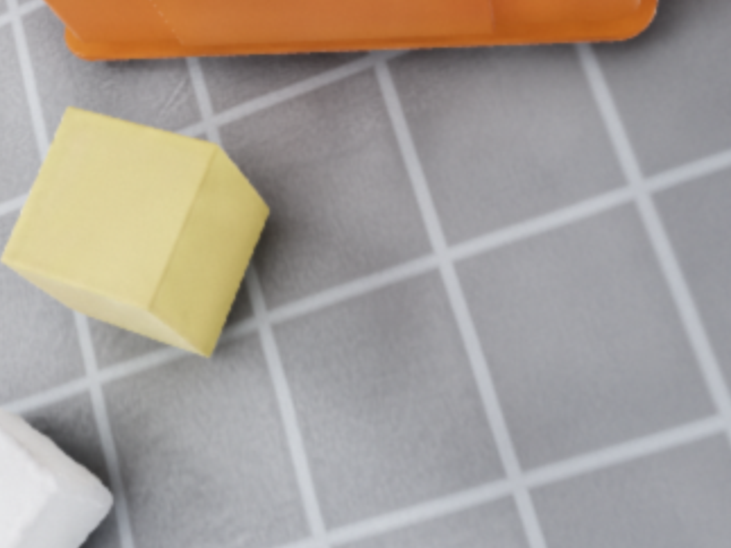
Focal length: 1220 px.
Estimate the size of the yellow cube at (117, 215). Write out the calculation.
True span ≈ 4.7 cm
Opposite edges: (34, 182), (246, 268)
Span in pixels = sqrt((246 - 34)^2 + (268 - 182)^2) = 229 px
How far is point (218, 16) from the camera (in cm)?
25.2
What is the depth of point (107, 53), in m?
0.273
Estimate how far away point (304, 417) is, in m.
0.244
